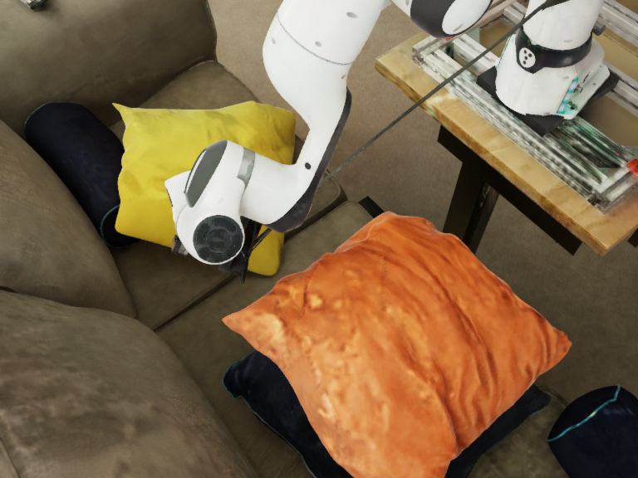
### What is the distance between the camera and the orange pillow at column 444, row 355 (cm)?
88.0

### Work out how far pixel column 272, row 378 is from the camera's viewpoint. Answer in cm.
105.1

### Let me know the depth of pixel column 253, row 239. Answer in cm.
100.4

